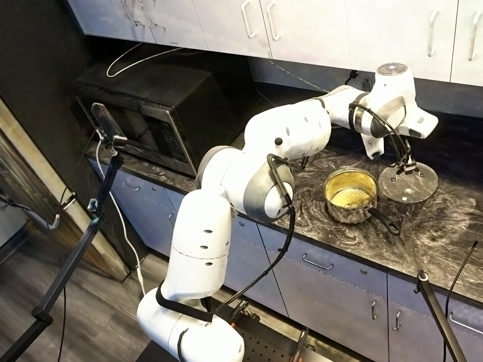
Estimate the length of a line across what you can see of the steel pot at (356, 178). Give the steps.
Actual size ≈ 14.3 cm
Opposite edges: (335, 218), (376, 199)
Size in pixels = √((376 - 335)² + (218 - 199)²) = 45 px
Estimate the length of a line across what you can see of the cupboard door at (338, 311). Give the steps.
Actual size ≈ 48.0 cm
Opposite edges: (279, 288), (388, 332)
Size in pixels = √((388 - 279)² + (332 - 288)²) = 118 px
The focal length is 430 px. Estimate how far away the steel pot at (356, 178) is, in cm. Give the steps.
Depth = focal length · actual size / size in pixels = 430 · 14.3 / 45 = 136.6 cm
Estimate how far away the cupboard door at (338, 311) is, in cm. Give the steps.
Depth = focal length · actual size / size in pixels = 430 · 48.0 / 118 = 174.9 cm
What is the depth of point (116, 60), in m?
1.840
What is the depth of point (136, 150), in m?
1.894
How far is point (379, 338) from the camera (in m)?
1.655
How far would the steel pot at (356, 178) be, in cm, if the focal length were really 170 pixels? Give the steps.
Depth = focal length · actual size / size in pixels = 170 · 14.3 / 45 = 54.0 cm
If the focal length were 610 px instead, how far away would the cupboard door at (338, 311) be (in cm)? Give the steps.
Depth = focal length · actual size / size in pixels = 610 · 48.0 / 118 = 248.1 cm
